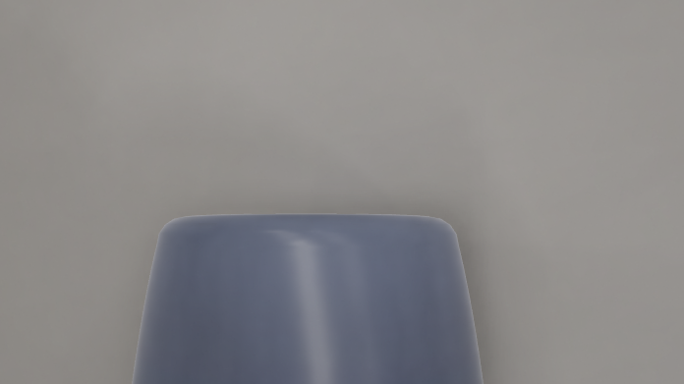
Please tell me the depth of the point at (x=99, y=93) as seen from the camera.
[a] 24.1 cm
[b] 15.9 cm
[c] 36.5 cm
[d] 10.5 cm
b
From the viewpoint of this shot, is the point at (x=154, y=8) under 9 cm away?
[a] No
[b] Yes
a
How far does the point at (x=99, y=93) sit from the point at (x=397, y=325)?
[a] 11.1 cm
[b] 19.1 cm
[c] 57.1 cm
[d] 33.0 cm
a
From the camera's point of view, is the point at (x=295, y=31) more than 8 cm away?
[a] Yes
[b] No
a
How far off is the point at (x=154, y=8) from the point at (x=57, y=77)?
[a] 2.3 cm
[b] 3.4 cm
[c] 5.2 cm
b
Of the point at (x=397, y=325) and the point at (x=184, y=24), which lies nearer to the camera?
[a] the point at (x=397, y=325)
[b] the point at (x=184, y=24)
a
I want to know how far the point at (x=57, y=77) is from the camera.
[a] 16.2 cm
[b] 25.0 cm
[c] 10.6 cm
a
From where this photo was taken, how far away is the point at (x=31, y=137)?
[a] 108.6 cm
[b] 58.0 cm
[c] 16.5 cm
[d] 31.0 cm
c
